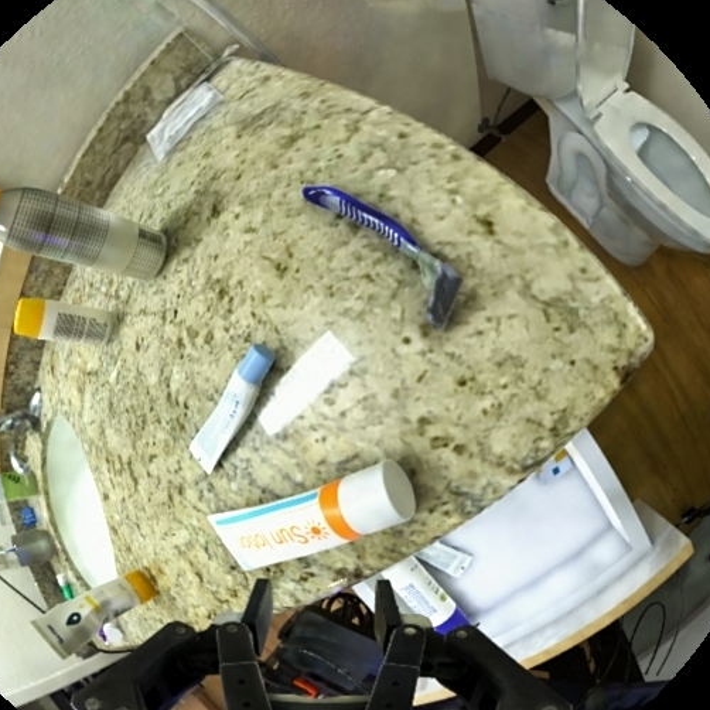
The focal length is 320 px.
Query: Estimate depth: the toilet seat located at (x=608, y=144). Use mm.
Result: 441 millimeters
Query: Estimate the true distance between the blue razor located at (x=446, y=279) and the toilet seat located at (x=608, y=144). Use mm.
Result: 756 millimeters
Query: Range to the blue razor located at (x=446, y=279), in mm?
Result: 134 millimeters
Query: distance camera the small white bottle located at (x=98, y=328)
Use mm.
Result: 263 millimeters
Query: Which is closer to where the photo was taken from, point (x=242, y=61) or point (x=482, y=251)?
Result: point (x=482, y=251)
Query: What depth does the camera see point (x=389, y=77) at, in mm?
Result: 481 millimeters
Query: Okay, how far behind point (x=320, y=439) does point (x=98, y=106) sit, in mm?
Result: 35 millimeters
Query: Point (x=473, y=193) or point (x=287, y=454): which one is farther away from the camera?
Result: point (x=287, y=454)
